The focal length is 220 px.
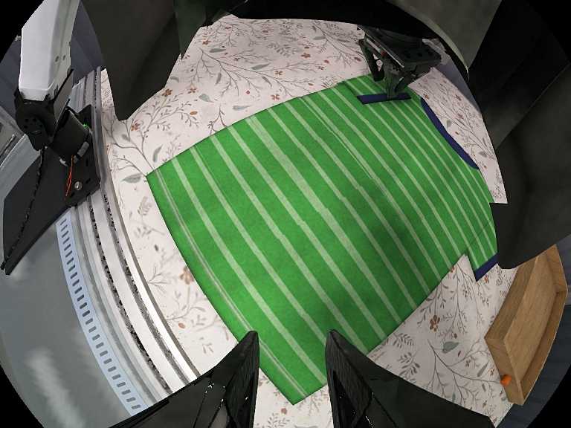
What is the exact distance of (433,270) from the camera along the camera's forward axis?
0.222 metres

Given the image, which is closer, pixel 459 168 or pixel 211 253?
pixel 211 253

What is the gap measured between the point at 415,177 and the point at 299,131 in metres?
0.166

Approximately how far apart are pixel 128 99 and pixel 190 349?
0.803 ft

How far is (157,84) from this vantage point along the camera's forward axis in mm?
13

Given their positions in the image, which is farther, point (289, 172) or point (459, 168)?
point (459, 168)

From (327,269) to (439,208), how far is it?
177 mm

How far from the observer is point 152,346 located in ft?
0.591

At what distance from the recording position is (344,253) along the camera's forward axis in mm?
223

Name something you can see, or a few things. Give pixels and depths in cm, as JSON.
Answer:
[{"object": "box", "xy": [505, 324], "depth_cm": 17.8}]

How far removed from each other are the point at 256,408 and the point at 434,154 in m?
0.404

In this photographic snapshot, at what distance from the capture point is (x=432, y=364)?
0.189 m

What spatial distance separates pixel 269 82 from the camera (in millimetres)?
302

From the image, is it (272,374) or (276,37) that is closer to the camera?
(272,374)

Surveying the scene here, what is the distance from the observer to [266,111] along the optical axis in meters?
0.275

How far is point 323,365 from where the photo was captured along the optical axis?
18.5cm

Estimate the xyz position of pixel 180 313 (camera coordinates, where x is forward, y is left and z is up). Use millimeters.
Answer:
(197, 109, -104)

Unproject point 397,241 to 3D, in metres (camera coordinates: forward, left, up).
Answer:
(0.230, -0.128, -0.032)
